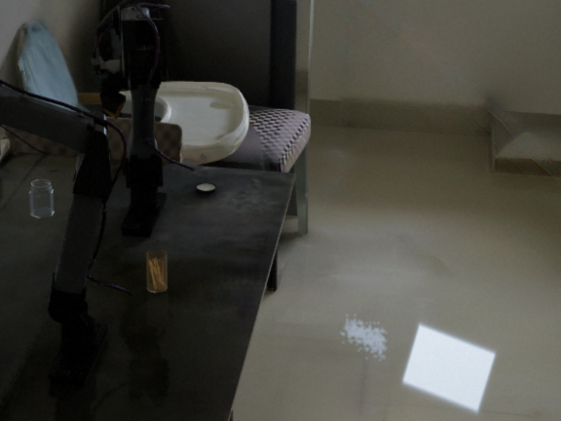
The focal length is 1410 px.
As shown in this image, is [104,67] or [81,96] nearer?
[104,67]

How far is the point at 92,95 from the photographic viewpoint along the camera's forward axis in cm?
405.5

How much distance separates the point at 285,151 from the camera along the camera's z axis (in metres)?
4.322

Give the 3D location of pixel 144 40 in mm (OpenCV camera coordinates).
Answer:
(-291, -364, 3011)

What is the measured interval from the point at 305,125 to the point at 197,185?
48.67 inches

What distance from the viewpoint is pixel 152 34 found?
301.0 cm

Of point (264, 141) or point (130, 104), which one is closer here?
point (130, 104)

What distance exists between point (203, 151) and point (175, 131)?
19.1 cm

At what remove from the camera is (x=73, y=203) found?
246.3 centimetres

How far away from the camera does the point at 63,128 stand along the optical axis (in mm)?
2406

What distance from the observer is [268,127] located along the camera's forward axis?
14.709ft

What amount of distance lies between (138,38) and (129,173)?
313 millimetres

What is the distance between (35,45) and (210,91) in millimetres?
535

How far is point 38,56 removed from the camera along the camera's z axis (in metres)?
3.872

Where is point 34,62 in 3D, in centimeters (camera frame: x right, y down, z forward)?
(-67.0, -40.2, 382.4)

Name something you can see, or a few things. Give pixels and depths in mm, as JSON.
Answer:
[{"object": "toothpick container", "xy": [159, 271], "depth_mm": 2853}, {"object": "empty clear jar", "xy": [42, 186], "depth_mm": 3152}]

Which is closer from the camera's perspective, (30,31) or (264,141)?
(30,31)

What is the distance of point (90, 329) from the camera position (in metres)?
2.582
